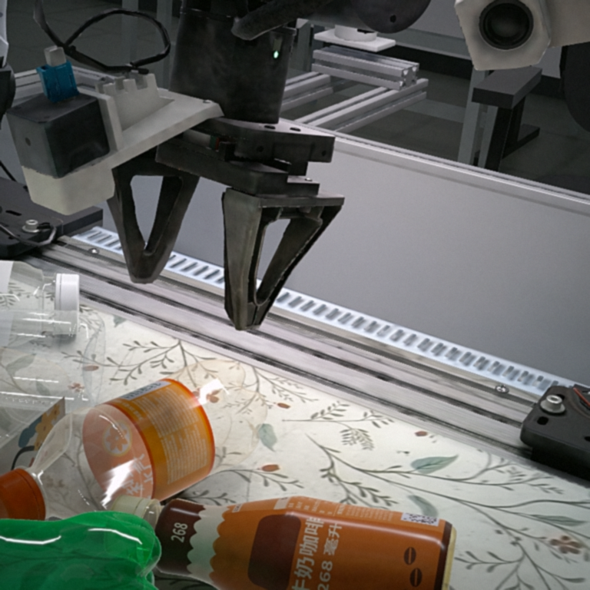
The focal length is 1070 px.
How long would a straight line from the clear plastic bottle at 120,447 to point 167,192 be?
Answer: around 15.1 centimetres
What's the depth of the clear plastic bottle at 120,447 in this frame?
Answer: around 52.0 centimetres
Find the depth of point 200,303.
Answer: around 80.1 centimetres
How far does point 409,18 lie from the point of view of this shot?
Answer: around 46.2 centimetres
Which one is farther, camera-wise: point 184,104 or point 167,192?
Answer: point 167,192
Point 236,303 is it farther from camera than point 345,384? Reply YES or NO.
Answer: NO
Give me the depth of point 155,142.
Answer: around 48.2 centimetres
